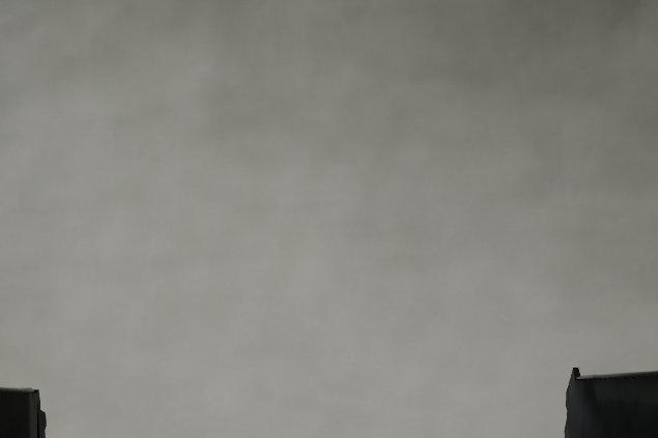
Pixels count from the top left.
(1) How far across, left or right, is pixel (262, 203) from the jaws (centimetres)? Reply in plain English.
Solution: The sideways correction needed to align the end effector with pixel (262, 203) is 1.7 cm left.
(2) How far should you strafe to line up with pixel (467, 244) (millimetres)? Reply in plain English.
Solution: The lateral shift required before the jaws line up with pixel (467, 244) is 57 mm right.
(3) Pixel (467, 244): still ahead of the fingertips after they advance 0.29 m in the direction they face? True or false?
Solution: false
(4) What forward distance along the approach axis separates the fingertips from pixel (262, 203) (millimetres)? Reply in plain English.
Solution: For the fingertips to be even with pixel (262, 203), the arm must advance 146 mm.
